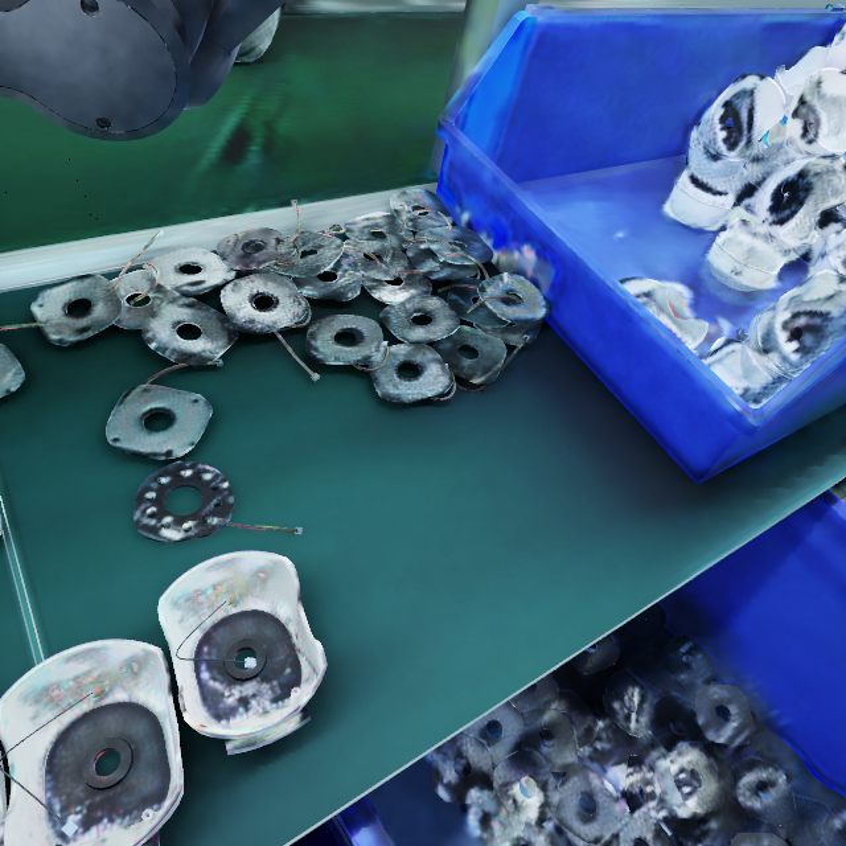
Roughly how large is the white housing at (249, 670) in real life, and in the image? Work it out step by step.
Real size: about 9.2 cm
Edges: (212, 558), (273, 741)
Size in pixels = sqrt((273 - 212)^2 + (741 - 558)^2) = 193 px
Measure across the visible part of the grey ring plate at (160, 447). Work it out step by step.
Real size: about 6.2 cm
Edges: (113, 446), (200, 396)
Size in pixels = sqrt((200 - 113)^2 + (446 - 396)^2) = 100 px
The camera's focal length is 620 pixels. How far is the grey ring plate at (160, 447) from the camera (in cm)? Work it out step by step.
Depth = focal length * real size / size in pixels = 620 * 6.2 / 100 = 38.4 cm
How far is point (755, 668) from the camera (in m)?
0.67
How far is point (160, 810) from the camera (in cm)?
27.4
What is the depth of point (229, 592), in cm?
33.1
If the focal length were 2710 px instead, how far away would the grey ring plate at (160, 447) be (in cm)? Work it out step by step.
Depth = focal length * real size / size in pixels = 2710 * 6.2 / 100 = 168.0 cm
